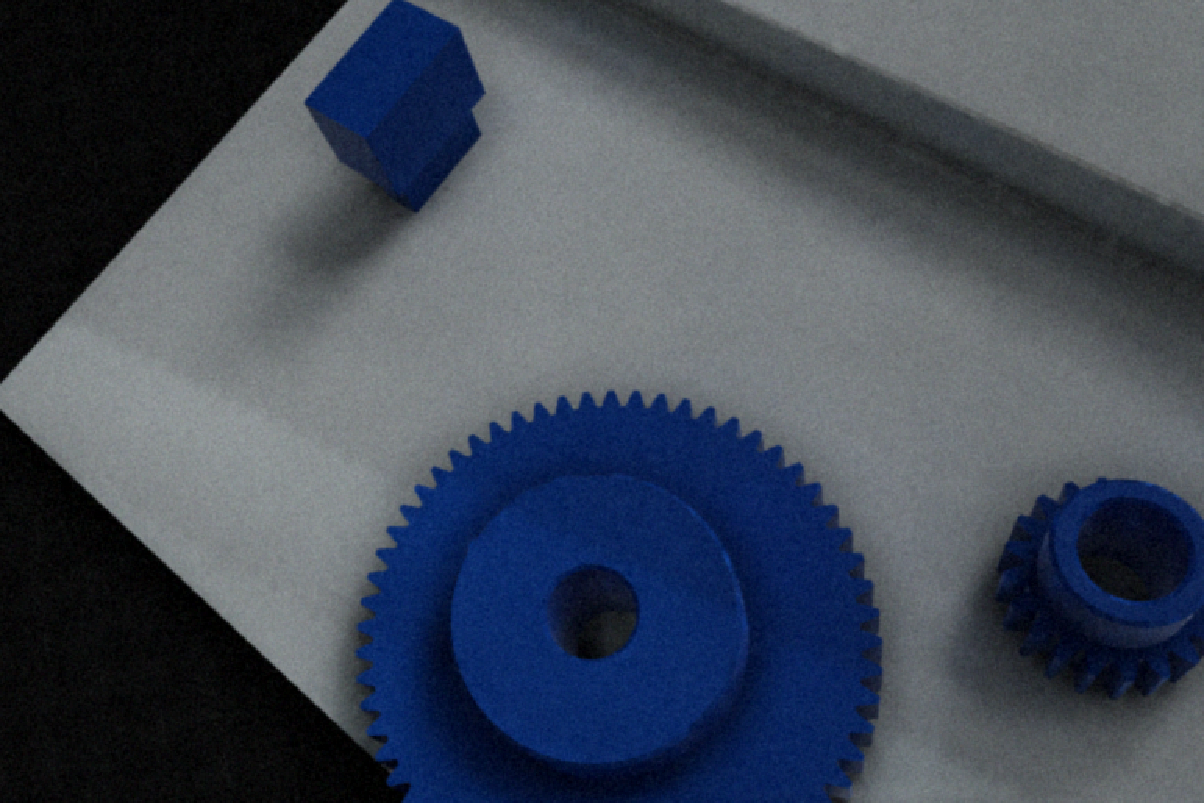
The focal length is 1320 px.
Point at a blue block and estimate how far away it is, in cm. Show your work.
Location: (425, 132)
Endpoints: (351, 168), (462, 35)
Size in the image = sqrt((462 - 351)**2 + (168 - 35)**2) = 173 px
Real size ~ 2.6 cm
Distance = focal length * real size / size in the image = 1320 * 2.6 / 173 = 19.8 cm
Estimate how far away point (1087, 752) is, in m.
0.148
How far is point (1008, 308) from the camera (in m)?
0.172
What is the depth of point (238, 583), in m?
0.185
